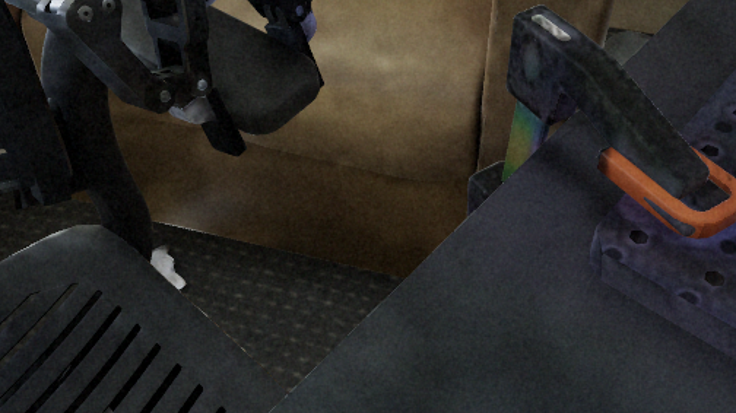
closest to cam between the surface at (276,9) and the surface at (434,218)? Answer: The surface at (276,9)
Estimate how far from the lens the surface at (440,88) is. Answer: Around 30.6 in
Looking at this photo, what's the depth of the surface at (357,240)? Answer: Around 38.5 in
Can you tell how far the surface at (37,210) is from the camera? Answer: Around 50.0 in
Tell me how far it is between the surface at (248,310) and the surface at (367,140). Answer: Around 15.9 in
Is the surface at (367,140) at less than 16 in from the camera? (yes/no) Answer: No
